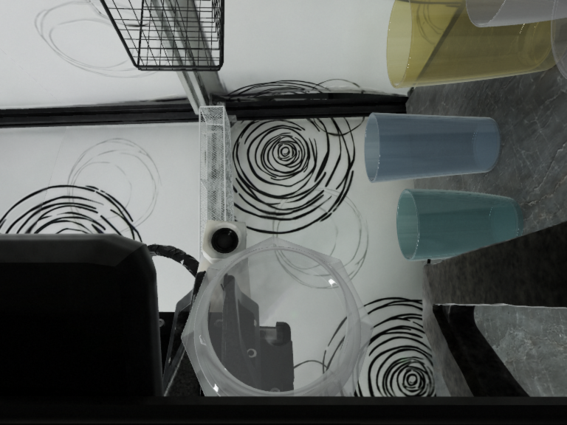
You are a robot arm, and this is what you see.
depth gap the point at (383,189) vs the clear glass at (266,302)	704 mm
depth gap the white wire basket at (228,136) vs the black wire basket at (173,68)	387 mm
depth gap the point at (389,110) vs the tall blue glass at (418,152)	396 mm
depth gap the point at (56,153) vs the point at (199,416)	857 mm
depth gap the point at (167,262) vs the point at (172,356)	580 mm
the point at (40,257) range from camera	20 mm
3D dist the clear glass at (266,302) to the black wire basket at (173,68)	341 mm
the white wire basket at (228,136) → the tall blue glass at (418,152) length	436 mm
